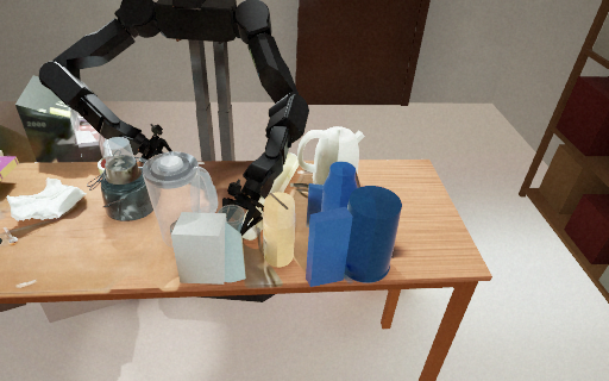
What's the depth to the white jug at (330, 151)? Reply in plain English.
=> Its depth is about 4.6 ft.
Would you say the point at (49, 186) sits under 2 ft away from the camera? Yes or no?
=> no
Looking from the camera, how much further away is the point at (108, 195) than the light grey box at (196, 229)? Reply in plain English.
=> The point at (108, 195) sits 0.7 ft further back.
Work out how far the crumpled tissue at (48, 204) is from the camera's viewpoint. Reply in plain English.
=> Roughly 4.4 ft.
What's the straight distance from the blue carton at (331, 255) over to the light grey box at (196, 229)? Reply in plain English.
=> Best guess: 1.1 ft.
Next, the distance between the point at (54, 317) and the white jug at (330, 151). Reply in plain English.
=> Approximately 5.3 ft.
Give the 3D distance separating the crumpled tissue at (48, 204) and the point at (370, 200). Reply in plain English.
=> Close to 3.1 ft.
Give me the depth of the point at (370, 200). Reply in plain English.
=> It's 3.7 ft away.
